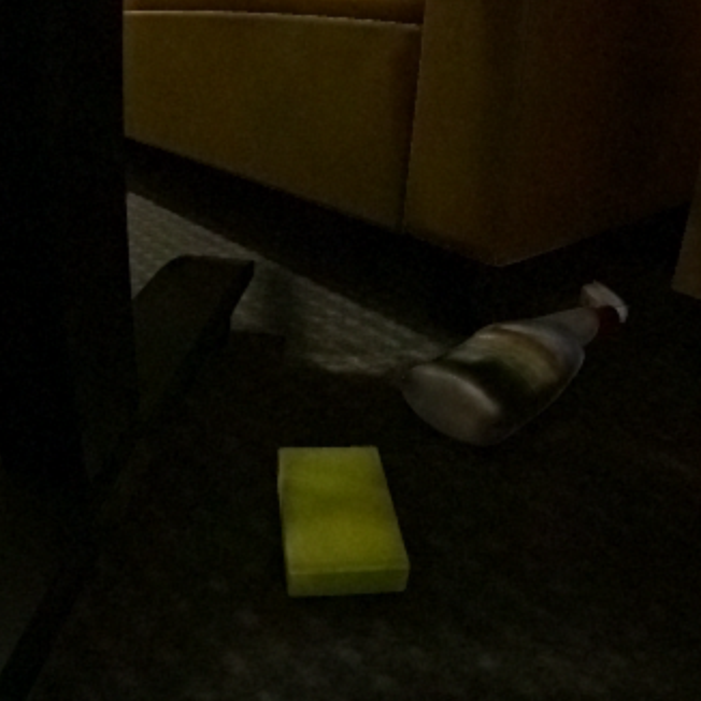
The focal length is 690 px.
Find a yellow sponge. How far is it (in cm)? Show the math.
Location: (332, 504)
Opposite edges: (281, 524), (395, 515)
Apparent size = √((395 − 281)² + (524 − 515)²) = 114 px
Real size ≈ 6.8 cm
Distance from the camera = focal length × real size / apparent size = 690 × 6.8 / 114 = 41.2 cm
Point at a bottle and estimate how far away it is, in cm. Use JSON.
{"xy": [482, 388], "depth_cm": 48.4}
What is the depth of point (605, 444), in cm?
51.5
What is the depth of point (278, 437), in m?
0.504
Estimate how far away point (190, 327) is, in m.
0.475
